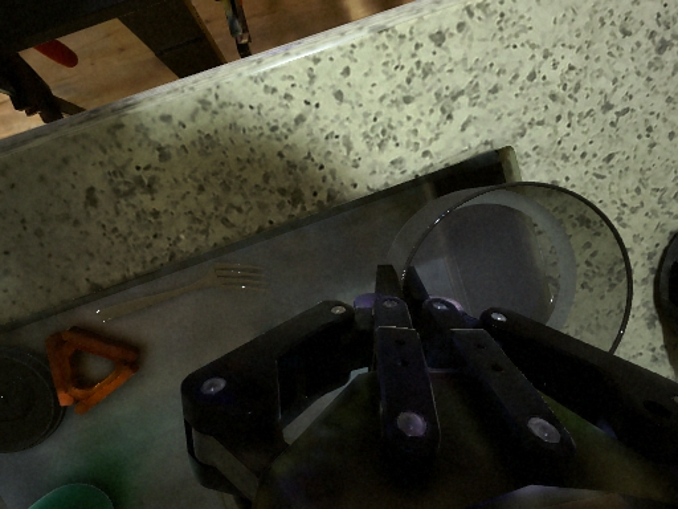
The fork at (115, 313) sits 34.7 centimeters from the camera.
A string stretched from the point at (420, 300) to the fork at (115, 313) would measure 32.7 centimeters.
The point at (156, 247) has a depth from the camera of 19.8 centimeters.
